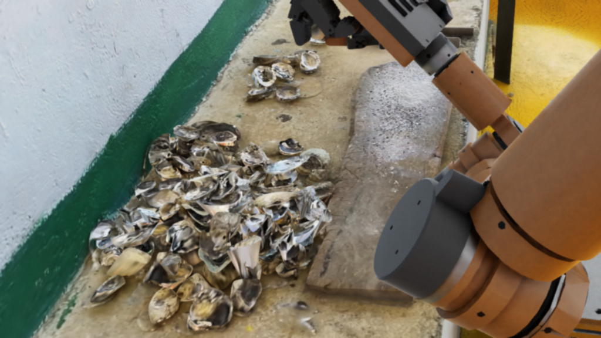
The camera sees point (224, 149) at a depth of 1208 millimetres.
The camera sees the oyster shell @ (299, 229) at a depth of 1004 millimetres.
The camera sees point (417, 41) at a depth of 791 millimetres.
The camera sees point (390, 71) at a depth of 1355 millimetres.
